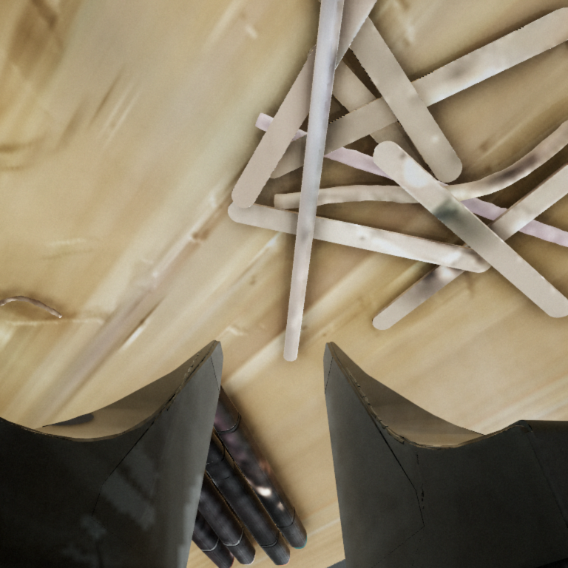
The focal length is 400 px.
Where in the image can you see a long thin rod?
(319,105)

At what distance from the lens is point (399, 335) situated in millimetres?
199

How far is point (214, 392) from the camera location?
0.13m

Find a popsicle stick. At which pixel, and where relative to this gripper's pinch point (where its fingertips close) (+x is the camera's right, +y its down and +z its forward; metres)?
[417,112], offset (0.051, -0.079, -0.003)

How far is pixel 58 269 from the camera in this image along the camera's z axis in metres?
0.20

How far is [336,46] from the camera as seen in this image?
5.02 inches

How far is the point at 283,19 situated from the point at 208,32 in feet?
0.09

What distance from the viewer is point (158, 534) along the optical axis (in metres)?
0.08

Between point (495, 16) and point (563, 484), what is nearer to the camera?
point (563, 484)

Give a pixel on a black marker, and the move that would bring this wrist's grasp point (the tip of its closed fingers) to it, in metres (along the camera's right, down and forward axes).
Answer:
(288, 524), offset (0.007, 0.138, 0.117)

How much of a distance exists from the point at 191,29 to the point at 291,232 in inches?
3.31

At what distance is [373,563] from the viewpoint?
0.08m

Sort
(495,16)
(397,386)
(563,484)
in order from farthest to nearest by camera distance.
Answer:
(397,386) → (495,16) → (563,484)

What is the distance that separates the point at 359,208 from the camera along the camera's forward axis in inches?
6.69

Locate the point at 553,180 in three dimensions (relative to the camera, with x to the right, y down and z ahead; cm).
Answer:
(9.9, -3.8, 14.7)

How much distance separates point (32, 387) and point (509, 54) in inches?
11.43

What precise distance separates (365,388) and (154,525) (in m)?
0.05

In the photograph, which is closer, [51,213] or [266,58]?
[266,58]

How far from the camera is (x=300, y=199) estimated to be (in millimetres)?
157

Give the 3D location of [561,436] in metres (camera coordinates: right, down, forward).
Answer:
(0.022, 0.012, 0.032)
